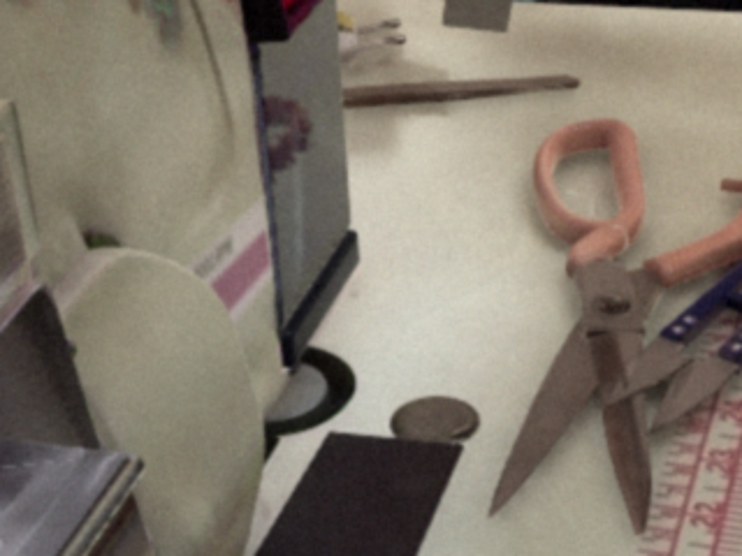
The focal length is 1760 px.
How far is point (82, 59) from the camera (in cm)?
39.5
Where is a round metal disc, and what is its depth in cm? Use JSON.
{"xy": [413, 422], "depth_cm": 51.0}
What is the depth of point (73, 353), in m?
0.365
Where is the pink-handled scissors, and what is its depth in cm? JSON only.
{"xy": [604, 316], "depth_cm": 53.8}
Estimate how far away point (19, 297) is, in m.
0.351
